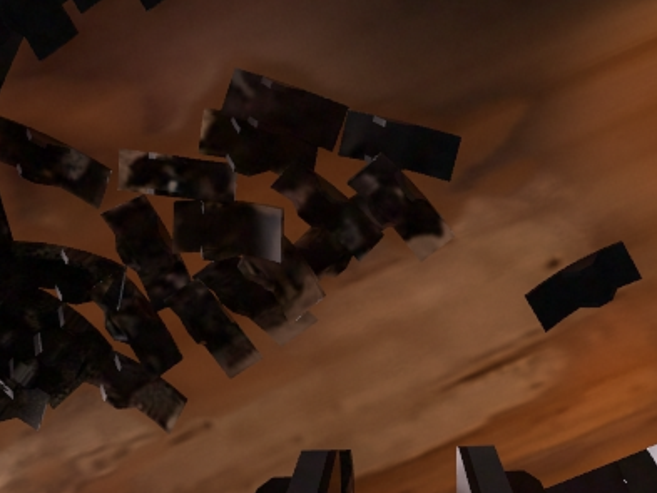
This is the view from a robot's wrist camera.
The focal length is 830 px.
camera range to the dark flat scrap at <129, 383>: 9.4 inches
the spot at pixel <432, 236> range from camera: 8.6 inches
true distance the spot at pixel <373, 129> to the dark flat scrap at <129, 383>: 3.9 inches
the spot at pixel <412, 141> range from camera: 8.5 inches
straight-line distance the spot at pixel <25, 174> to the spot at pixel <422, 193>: 4.0 inches
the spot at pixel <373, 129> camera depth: 8.5 inches
